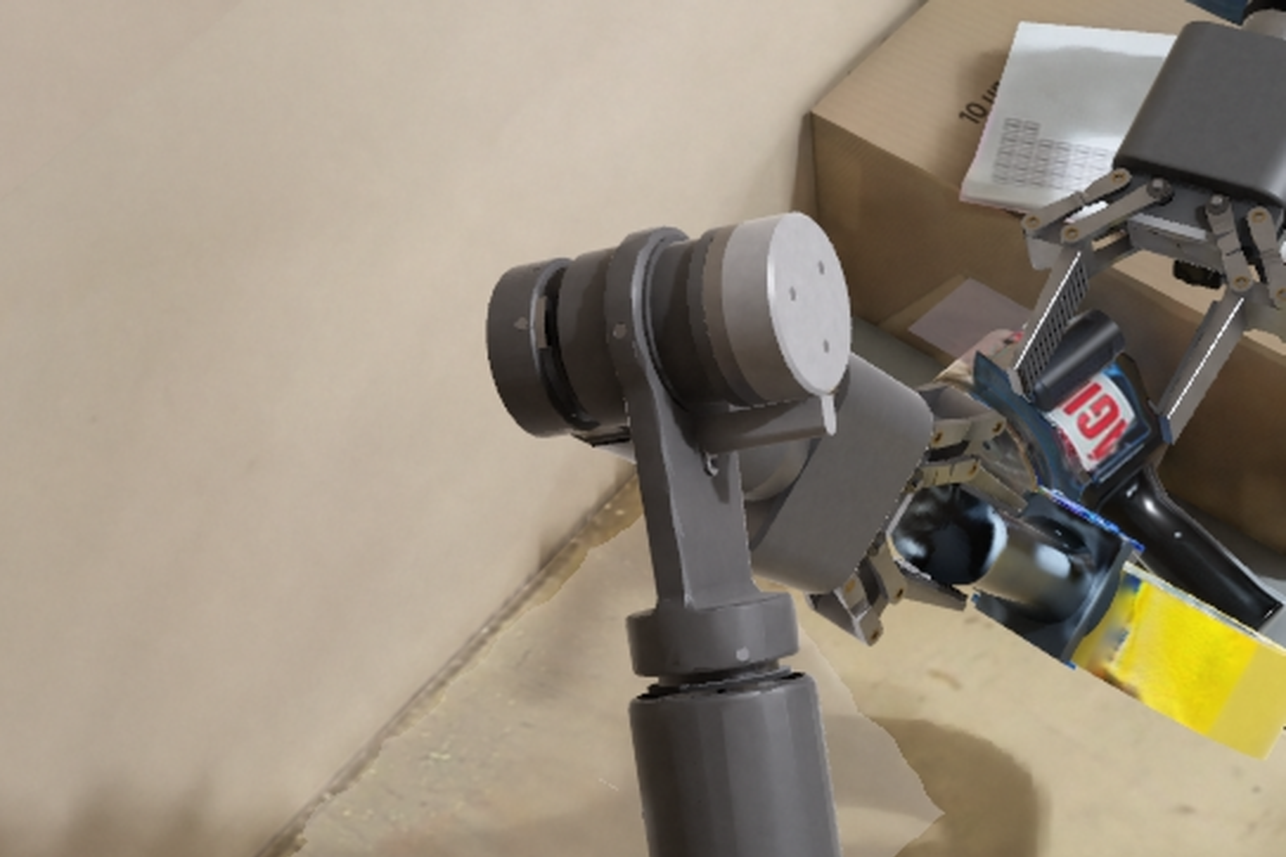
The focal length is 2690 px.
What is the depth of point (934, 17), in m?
1.58
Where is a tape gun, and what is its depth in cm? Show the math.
Location: (1064, 566)
Edges: (1066, 665), (1141, 545)
Span in pixels = sqrt((1141 - 1066)^2 + (665 - 545)^2) = 142 px
Actual span: about 6.2 cm
Depth = focal length * actual span / span in pixels = 2690 * 6.2 / 142 = 117.5 cm
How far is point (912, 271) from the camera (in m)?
1.58
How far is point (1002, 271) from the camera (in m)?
1.51
